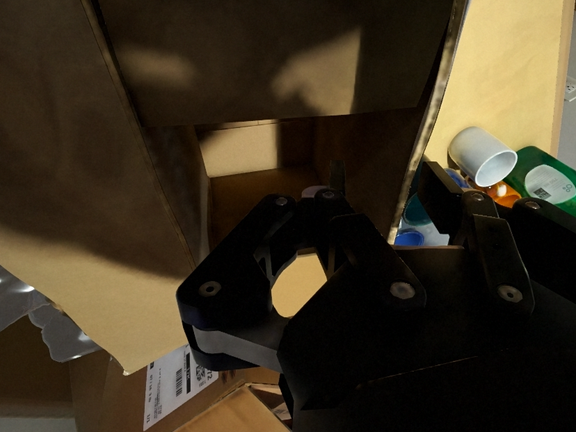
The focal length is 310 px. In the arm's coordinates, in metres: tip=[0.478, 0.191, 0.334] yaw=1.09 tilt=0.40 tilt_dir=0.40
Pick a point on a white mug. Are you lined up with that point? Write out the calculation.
White mug: at (476, 154)
Where the gripper would land: (278, 30)
Offset right in the image ≈ 0.308 m
Offset up in the image ≈ -0.197 m
Image right, in the arm's axes = (cos(yaw), sin(yaw)) = (cos(1.09), sin(1.09)) = (0.462, 0.887)
Image up, in the arm's axes = (-sin(yaw), cos(yaw)) = (-0.887, 0.462)
Move = offset right × image right + offset up × image up = 0.308 × (0.462, 0.887) + (-0.197) × (-0.887, 0.462) = (0.317, 0.182) m
New position = tip + move = (0.478, 0.191) + (0.317, 0.182) = (0.795, 0.373) m
Length of the move = √(0.317² + 0.182²) = 0.366 m
Lined up (within 0.02 m)? 0.366 ≥ 0.02, so no
